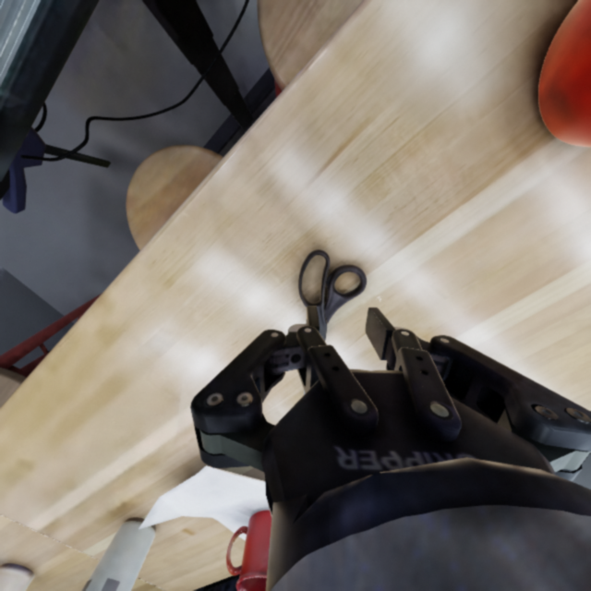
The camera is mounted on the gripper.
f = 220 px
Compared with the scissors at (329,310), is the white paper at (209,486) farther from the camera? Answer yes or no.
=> yes
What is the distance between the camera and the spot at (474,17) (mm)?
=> 160 millimetres
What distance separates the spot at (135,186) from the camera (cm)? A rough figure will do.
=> 50 centimetres
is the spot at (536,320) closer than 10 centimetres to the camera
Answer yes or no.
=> no
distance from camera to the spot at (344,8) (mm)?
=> 384 millimetres
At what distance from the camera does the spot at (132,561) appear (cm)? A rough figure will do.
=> 38 centimetres
